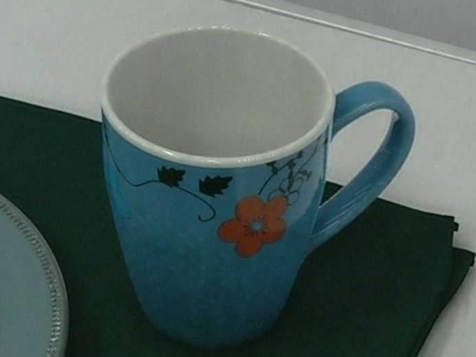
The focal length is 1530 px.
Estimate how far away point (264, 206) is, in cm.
52.1
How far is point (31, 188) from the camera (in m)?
0.648
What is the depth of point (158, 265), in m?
0.545
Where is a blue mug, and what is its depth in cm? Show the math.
Pixel: (232, 190)
Endpoints: (127, 269), (308, 52)
Size in pixels = √((308 − 127)² + (269 − 52)²) = 283 px
Actual size ≈ 10.3 cm
Distance = focal length × actual size / size in pixels = 1530 × 10.3 / 283 = 55.7 cm
